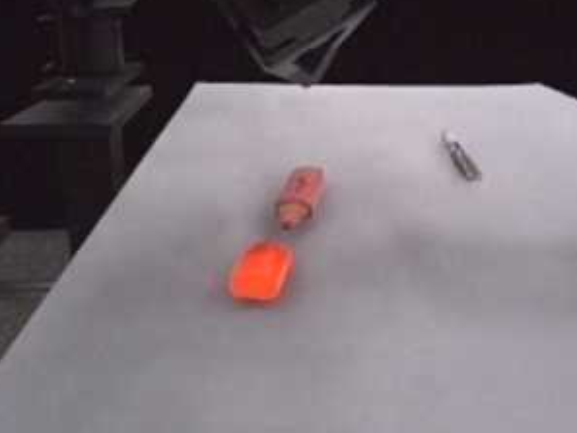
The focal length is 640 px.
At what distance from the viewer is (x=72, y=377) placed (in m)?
0.259

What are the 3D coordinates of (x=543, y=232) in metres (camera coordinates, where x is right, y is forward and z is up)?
(0.158, 0.391, -0.009)

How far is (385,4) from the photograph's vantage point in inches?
68.01

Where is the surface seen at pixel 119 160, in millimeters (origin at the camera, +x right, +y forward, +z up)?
(-194, 751, 66)

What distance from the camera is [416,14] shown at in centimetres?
172.2

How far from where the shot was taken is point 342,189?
471 mm

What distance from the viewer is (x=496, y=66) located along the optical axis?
1.808 m

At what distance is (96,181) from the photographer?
72.2 cm

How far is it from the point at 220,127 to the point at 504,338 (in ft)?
1.442

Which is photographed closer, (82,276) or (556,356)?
(556,356)

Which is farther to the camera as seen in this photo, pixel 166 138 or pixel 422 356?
pixel 166 138

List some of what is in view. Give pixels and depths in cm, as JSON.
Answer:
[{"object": "pink highlighter", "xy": [298, 191], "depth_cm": 42.0}]

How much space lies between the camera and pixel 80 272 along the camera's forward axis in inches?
13.62

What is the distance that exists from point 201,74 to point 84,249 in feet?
4.858

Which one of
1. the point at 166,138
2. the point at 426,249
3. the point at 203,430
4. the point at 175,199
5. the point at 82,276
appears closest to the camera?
the point at 203,430

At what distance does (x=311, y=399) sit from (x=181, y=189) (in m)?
0.262

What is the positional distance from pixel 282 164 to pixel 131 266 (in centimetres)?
21.0

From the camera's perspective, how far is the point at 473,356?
0.266m
